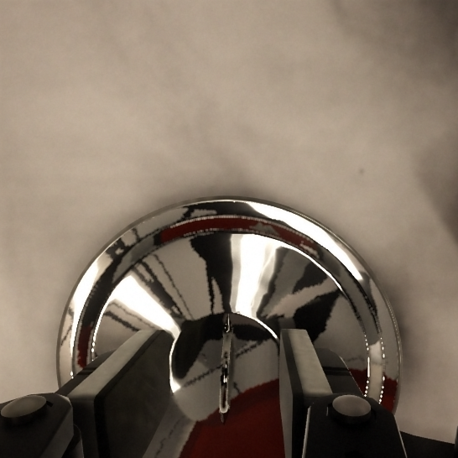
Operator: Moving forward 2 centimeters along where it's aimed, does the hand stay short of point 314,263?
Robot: no
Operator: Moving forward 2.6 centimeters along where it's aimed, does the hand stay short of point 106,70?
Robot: no
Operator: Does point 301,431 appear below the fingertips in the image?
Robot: yes
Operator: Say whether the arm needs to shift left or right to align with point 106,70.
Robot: left
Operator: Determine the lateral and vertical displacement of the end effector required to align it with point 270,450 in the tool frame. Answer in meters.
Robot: 0.013 meters to the right, then 0.029 meters down
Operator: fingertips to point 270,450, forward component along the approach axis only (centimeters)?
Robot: 0.6 centimeters
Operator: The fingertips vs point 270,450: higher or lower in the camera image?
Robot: higher
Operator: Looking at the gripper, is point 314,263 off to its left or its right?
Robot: right
